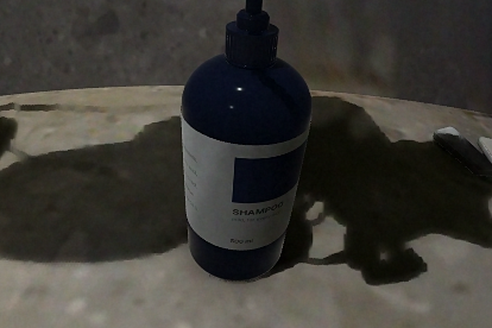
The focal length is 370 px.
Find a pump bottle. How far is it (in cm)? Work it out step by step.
Location: (239, 200)
Opposite edges: (183, 164), (300, 171)
Apparent span = √((300 - 183)² + (171 - 164)²) = 117 px
Actual span ≈ 6.6 cm
Distance = focal length × actual span / apparent span = 370 × 6.6 / 117 = 20.9 cm
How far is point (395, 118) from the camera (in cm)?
42.5
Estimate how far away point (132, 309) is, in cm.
24.2
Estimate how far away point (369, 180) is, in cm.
33.9
